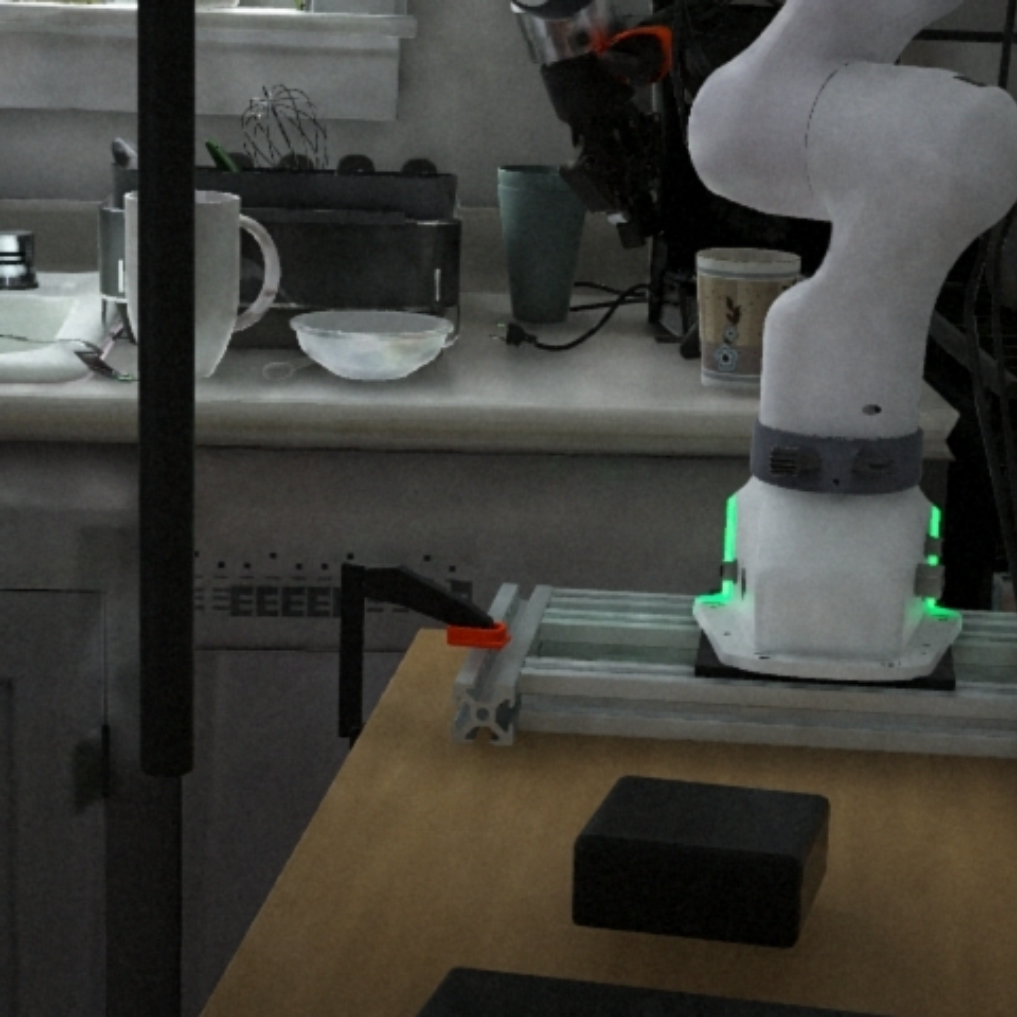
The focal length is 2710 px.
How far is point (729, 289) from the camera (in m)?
2.26
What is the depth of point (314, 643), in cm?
223.7
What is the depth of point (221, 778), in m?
2.25
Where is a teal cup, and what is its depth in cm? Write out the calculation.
Pixel: (547, 246)
Endpoints: (531, 323), (543, 190)
Apparent size = √((543 − 531)² + (323 − 190)²) = 134 px
Actual size ≈ 13.1 cm
Depth = focal length × actual size / apparent size = 2710 × 13.1 / 134 = 264.9 cm
